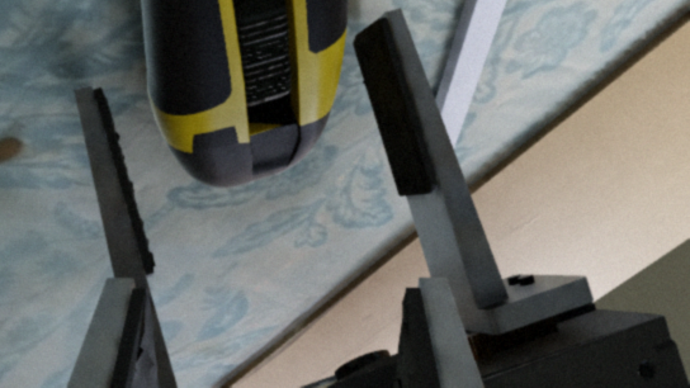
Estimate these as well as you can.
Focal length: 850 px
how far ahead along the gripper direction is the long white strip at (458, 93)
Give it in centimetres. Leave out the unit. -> 14.1
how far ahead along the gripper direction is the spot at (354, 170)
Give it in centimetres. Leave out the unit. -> 14.9
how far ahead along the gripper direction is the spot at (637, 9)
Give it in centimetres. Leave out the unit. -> 16.4
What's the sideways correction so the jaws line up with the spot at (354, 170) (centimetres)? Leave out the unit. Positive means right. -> 2.5
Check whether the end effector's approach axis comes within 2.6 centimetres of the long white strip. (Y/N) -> N.
